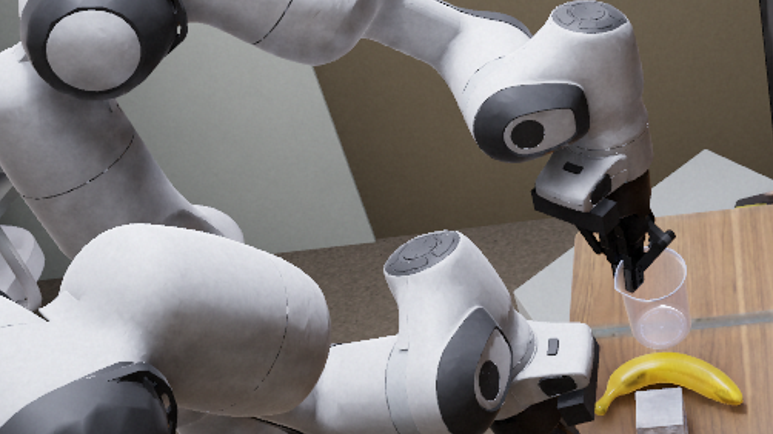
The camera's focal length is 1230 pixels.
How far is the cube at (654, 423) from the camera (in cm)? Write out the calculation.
Physical span ≈ 5.5 cm
Edge pixels: (636, 425), (686, 420)
Span in pixels = √((686 − 636)² + (425 − 420)²) = 50 px
Distance = focal length × physical span ÷ span in pixels = 1230 × 5.5 ÷ 50 = 135.3 cm
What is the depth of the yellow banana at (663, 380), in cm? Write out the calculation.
Physical span ≈ 14.2 cm
Edge pixels: (607, 385), (728, 376)
Span in pixels = √((728 − 607)² + (385 − 376)²) = 121 px
Distance = focal length × physical span ÷ span in pixels = 1230 × 14.2 ÷ 121 = 144.3 cm
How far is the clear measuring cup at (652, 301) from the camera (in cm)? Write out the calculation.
Physical span ≈ 7.0 cm
Edge pixels: (625, 309), (688, 292)
Span in pixels = √((688 − 625)² + (309 − 292)²) = 65 px
Distance = focal length × physical span ÷ span in pixels = 1230 × 7.0 ÷ 65 = 132.5 cm
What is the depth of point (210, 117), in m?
3.004
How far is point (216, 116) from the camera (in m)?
3.000
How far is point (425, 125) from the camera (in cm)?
299.9
